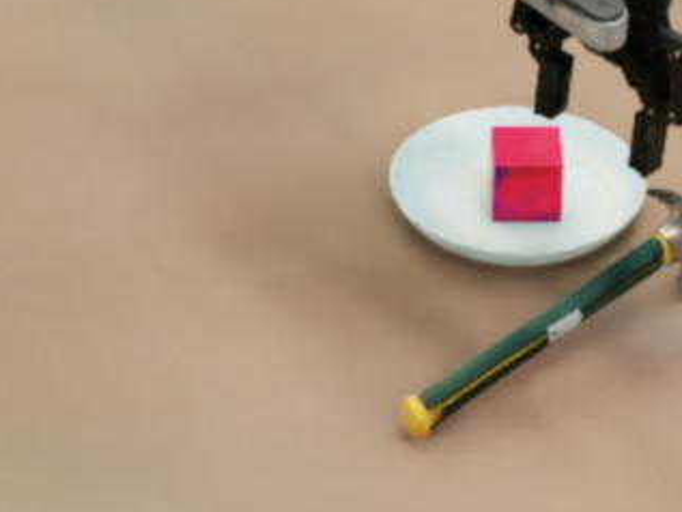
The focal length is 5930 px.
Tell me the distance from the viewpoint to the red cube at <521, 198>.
Roughly 4.20 meters.

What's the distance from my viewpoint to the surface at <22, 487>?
Roughly 3.96 meters.

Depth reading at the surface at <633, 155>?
Roughly 3.99 meters.

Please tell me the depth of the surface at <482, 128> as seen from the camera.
Roughly 4.29 meters.

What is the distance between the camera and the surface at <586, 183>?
Roughly 4.25 meters.

